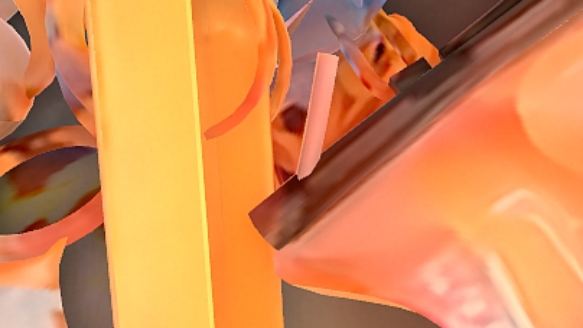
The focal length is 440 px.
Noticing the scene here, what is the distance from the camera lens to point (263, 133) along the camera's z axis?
0.293 ft

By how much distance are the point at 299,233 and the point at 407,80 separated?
0.119ft

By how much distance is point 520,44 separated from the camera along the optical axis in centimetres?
7.4

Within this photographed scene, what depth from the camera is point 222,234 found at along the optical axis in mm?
94

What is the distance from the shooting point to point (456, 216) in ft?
0.218

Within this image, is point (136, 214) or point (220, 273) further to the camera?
point (220, 273)

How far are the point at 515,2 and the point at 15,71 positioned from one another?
0.101 meters

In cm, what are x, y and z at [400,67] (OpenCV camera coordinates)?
(2.6, -2.3, 10.1)

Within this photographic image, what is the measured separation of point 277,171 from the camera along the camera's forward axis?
0.348ft

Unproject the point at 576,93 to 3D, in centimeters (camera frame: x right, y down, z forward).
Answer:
(5.1, -1.3, 7.0)

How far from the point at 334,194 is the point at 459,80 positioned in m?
0.032

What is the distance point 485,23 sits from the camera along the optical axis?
80mm

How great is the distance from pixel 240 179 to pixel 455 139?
1.68 inches

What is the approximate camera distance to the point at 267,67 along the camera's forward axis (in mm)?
83

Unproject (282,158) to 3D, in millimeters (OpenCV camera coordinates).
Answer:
(-1, -2, 107)

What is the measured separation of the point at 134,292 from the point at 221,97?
3.9cm

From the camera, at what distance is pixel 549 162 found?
2.67 inches

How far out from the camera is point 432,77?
79mm

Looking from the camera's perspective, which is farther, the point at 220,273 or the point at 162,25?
the point at 220,273

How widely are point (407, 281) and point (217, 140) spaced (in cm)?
4.6
